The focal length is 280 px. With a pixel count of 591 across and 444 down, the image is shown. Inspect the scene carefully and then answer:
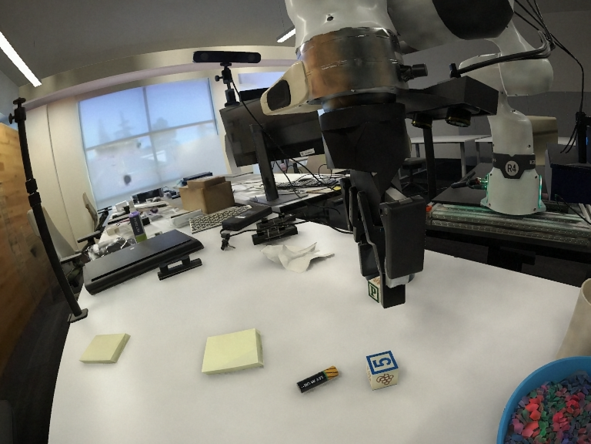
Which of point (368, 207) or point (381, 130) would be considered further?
point (368, 207)

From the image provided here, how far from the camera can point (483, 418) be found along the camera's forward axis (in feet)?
0.588

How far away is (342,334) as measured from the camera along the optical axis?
366 mm

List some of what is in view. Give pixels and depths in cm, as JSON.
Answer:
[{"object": "large carton", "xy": [212, 203], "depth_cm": 133.2}, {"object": "black laptop", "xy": [167, 251], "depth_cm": 76.6}, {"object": "wooden block", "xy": [384, 367], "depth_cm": 25.7}]

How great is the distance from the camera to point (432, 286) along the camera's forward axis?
42.6 centimetres

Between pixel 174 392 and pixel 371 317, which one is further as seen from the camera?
pixel 371 317

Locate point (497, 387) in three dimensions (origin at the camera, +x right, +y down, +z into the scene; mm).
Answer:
(219, 179, 206)

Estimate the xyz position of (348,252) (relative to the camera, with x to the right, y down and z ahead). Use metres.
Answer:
(0.122, 0.070, 0.629)

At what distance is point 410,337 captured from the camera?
328 mm

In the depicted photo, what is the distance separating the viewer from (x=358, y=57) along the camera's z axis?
163 millimetres

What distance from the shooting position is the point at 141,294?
22.75 inches

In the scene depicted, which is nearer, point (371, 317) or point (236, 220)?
point (371, 317)

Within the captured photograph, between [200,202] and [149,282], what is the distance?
0.765m

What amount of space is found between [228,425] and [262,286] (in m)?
0.320

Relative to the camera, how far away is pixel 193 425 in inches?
9.44

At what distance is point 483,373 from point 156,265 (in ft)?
2.591

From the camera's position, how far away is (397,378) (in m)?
0.256

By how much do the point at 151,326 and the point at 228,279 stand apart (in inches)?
8.06
